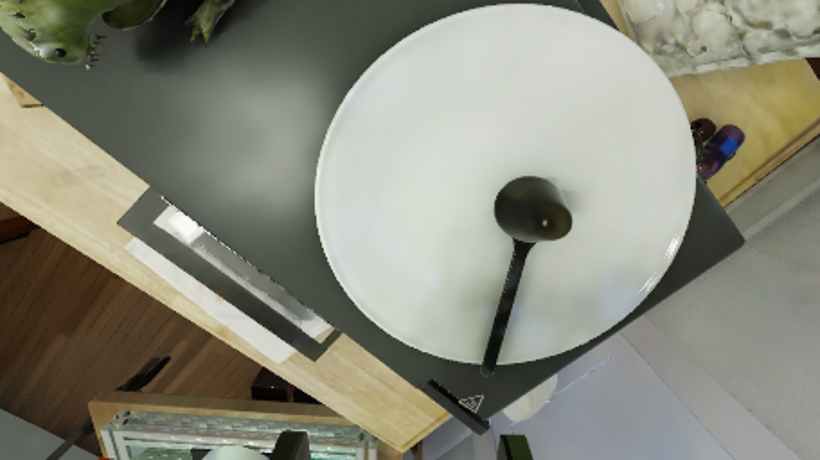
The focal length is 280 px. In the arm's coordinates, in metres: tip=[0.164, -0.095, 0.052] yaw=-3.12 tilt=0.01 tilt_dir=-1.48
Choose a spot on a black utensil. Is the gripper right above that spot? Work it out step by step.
Black utensil: at (518, 205)
Going straight down, the gripper lands at: (412, 293)
Offset right in the picture ≈ 0.048 m
Offset up in the picture ≈ 0.057 m
Picture right, in the arm's axes = (cos(yaw), sin(yaw)) = (cos(-3.12), sin(-3.12)) = (-1.000, -0.022)
Picture up, in the arm's axes = (-sin(yaw), cos(yaw)) = (0.022, -1.000)
Move = offset right · picture right + offset up · picture up = 0.048 · (-1.000, -0.022) + 0.057 · (0.022, -1.000) = (-0.047, -0.058) m
Goal = tip + move = (0.164, -0.095) + (-0.047, -0.058) = (0.117, -0.153) m
Length of the move = √((-0.047)² + (-0.058)²) = 0.075 m
Lined up (within 0.02 m)? 0.075 ≥ 0.02, so no
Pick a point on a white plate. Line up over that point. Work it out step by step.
White plate: at (619, 133)
Going straight down, the gripper lands at: (412, 293)
Offset right in the picture ≈ 0.096 m
Offset up in the picture ≈ 0.088 m
Picture right, in the arm's axes = (cos(yaw), sin(yaw)) = (cos(-3.12), sin(-3.12)) = (-1.000, -0.022)
Picture up, in the arm's axes = (-sin(yaw), cos(yaw)) = (0.022, -1.000)
Move = offset right · picture right + offset up · picture up = 0.096 · (-1.000, -0.022) + 0.088 · (0.022, -1.000) = (-0.094, -0.090) m
Goal = tip + move = (0.164, -0.095) + (-0.094, -0.090) = (0.070, -0.185) m
Length of the move = √((-0.094)² + (-0.090)²) = 0.130 m
Lined up already (within 0.02 m)? 0.130 ≥ 0.02, so no
